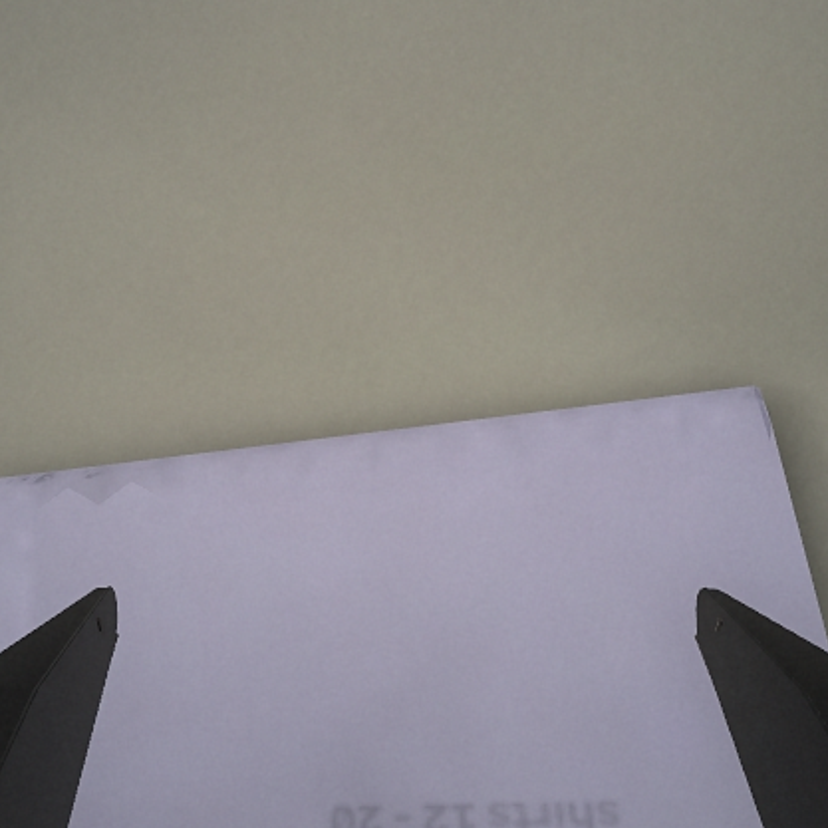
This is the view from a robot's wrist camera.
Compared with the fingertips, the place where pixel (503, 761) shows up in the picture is lower.
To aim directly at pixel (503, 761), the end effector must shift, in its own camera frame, down.
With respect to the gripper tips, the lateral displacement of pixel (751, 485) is 0.06 m to the right.
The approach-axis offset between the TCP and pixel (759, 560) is 0.04 m.
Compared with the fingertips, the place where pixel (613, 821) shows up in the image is lower.
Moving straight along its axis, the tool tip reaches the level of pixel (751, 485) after 0.05 m.
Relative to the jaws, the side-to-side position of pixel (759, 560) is 0.06 m to the right.
